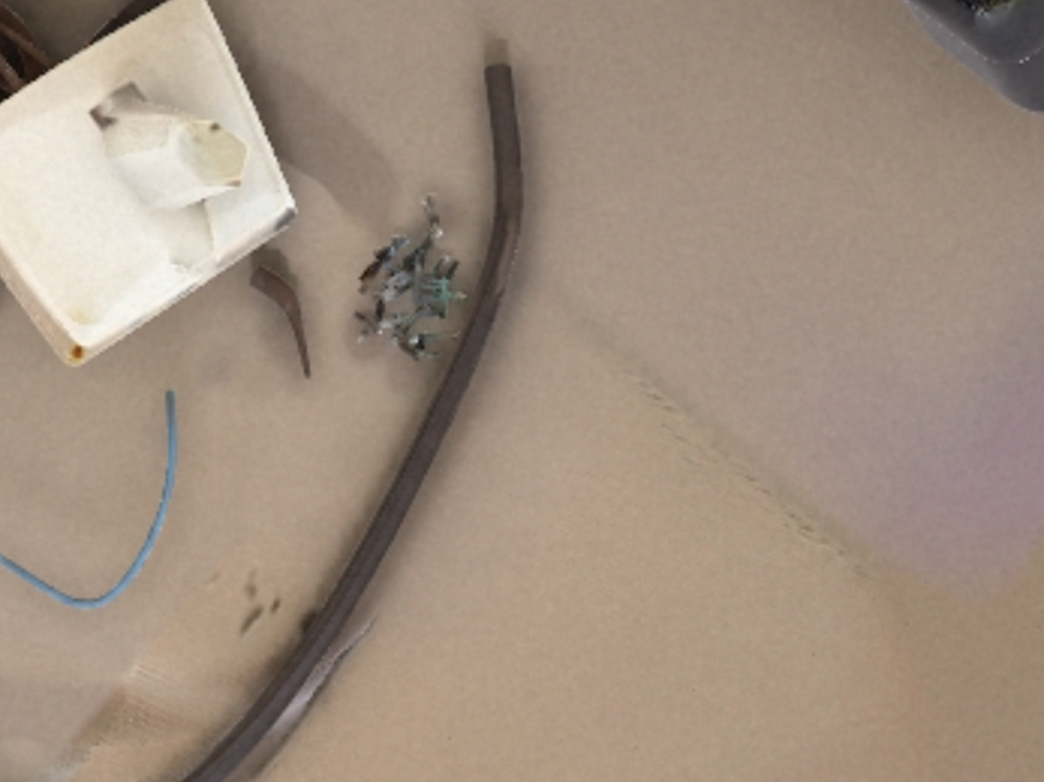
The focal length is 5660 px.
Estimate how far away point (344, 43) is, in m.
1.838
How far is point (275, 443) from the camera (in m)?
1.808
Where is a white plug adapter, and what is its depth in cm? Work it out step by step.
Pixel: (172, 166)
Opposite edges: (157, 207), (181, 111)
Apparent size = sqrt((181 - 157)**2 + (207 - 111)**2) = 99 px
Real size ~ 3.3 cm
Distance = focal length * real size / apparent size = 5660 * 3.3 / 99 = 188.7 cm
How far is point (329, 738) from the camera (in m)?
1.774
